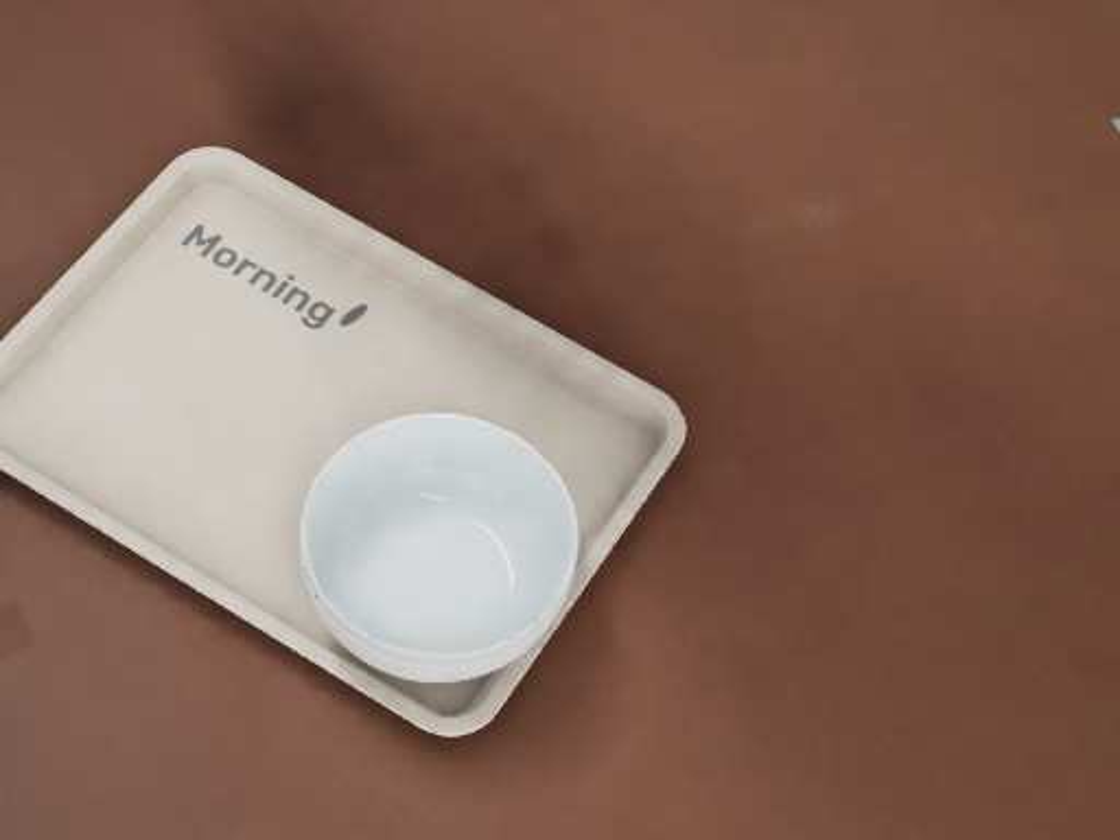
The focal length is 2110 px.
3 inches of clearance, enough for the white round container at <421, 587>?
No
